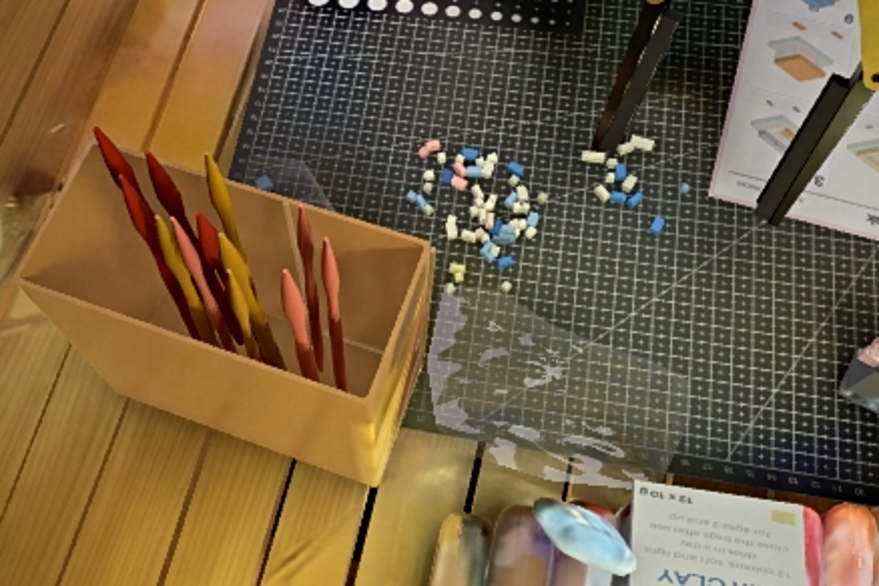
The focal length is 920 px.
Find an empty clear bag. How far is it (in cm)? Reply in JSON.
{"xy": [544, 404], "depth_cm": 44.5}
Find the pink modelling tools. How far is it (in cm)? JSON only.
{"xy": [310, 368], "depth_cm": 37.5}
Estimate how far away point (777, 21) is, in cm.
54.2
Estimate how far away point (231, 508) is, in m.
0.46
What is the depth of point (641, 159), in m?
0.51
